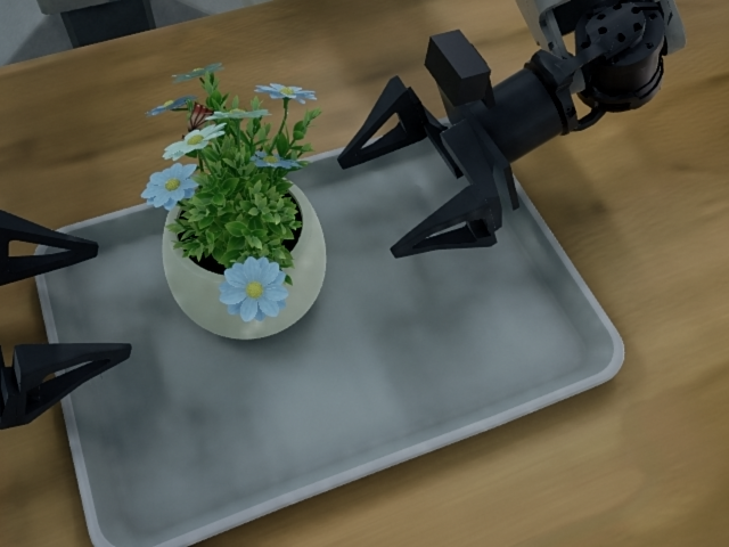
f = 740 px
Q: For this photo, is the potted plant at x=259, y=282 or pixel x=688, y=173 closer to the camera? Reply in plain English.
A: The potted plant at x=259, y=282, it seems.
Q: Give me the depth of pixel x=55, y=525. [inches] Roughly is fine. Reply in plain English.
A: The camera is 19 inches from pixel x=55, y=525.
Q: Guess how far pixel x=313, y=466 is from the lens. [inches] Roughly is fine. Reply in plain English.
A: It's 20 inches away.
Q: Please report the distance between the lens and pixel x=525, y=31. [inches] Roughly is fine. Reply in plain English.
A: Roughly 30 inches from the viewpoint.
